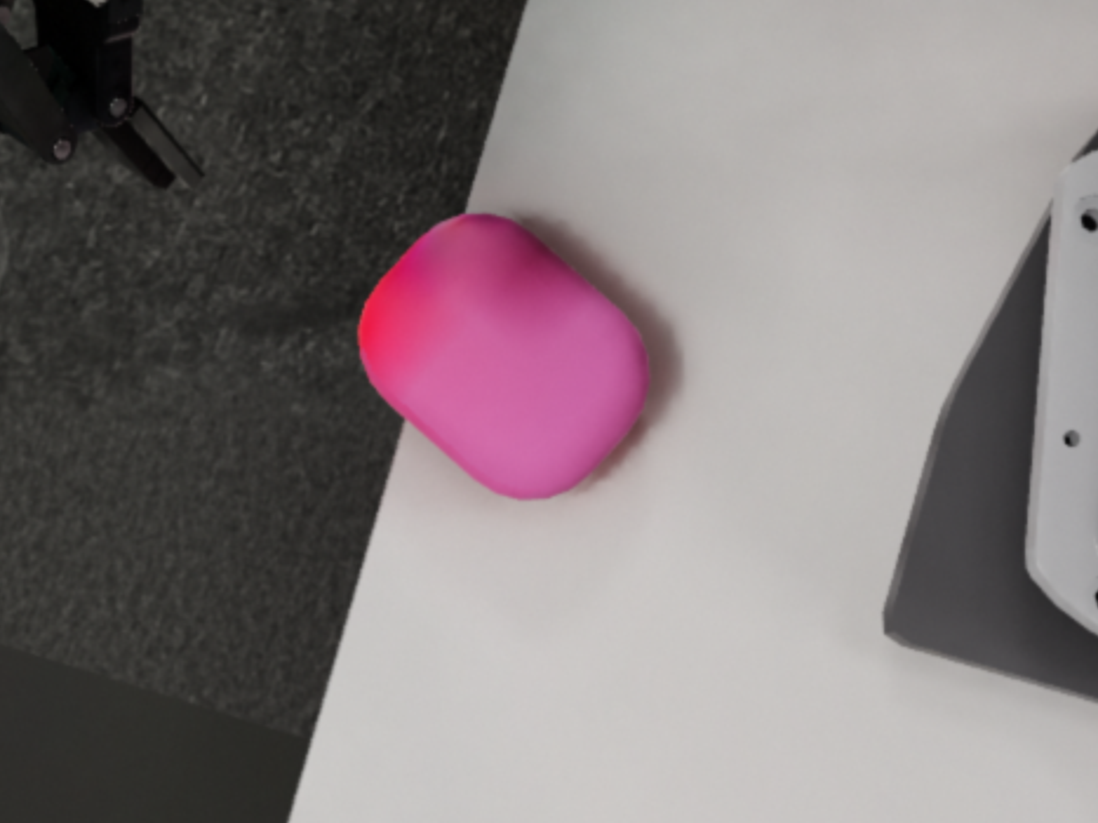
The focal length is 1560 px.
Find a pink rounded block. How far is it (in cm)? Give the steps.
Pixel: (532, 431)
Edges: (397, 261), (611, 452)
Apparent size = √((611 - 397)² + (452 - 261)²) = 287 px
Real size ≈ 10.1 cm
Depth = focal length · real size / apparent size = 1560 · 10.1 / 287 = 54.9 cm
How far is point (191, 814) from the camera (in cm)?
131.7
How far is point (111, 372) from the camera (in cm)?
133.6
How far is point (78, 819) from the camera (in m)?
1.32
